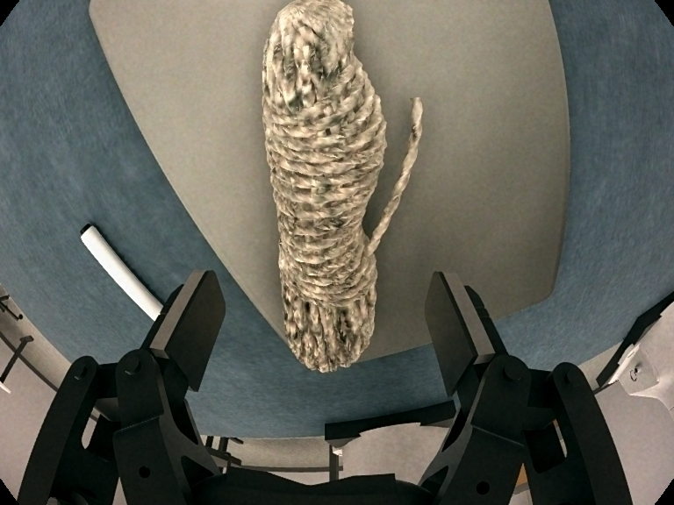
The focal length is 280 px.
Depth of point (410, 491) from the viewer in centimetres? 3.6
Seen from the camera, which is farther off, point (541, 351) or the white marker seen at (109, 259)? point (541, 351)
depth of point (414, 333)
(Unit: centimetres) 19.0
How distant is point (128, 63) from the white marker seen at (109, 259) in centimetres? 13.6
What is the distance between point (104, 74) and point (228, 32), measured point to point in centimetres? 8.8
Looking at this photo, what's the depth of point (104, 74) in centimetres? 9.6
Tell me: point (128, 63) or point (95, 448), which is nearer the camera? point (95, 448)
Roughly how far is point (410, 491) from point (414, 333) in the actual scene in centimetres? 16.1
